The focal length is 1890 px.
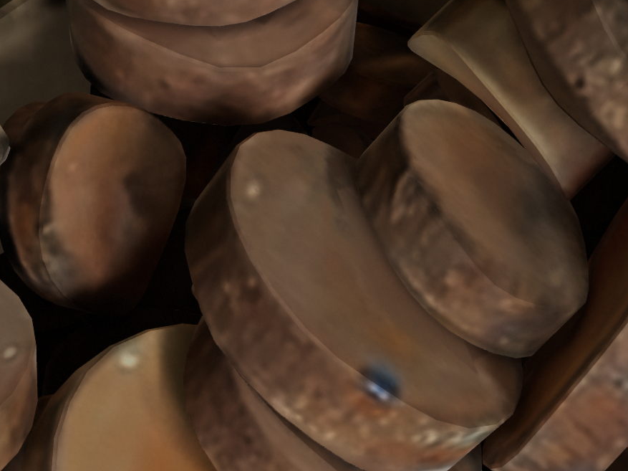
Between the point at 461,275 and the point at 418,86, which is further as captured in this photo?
the point at 418,86

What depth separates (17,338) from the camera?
42.1cm

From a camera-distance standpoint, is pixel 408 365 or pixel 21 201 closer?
pixel 408 365

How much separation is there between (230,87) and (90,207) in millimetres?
44

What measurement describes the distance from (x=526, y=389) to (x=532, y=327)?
2.1 cm

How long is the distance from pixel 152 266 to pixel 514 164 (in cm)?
9.3

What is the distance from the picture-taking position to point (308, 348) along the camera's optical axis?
1.279 feet

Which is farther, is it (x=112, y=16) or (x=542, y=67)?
(x=112, y=16)

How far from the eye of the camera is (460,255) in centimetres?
41.5

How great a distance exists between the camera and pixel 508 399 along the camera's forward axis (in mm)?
420

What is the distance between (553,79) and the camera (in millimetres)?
405

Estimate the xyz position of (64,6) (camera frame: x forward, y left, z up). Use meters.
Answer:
(0.506, 0.067, 0.061)

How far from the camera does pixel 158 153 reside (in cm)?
46.7

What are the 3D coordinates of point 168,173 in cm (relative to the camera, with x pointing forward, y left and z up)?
(46.9, 3.6, 1.5)

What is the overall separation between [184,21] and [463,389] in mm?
117

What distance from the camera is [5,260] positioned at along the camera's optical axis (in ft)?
1.55

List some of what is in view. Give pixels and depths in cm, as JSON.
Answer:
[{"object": "loose wooden disc", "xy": [68, 188], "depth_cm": 44.5}]

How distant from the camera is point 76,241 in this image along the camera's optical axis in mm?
448
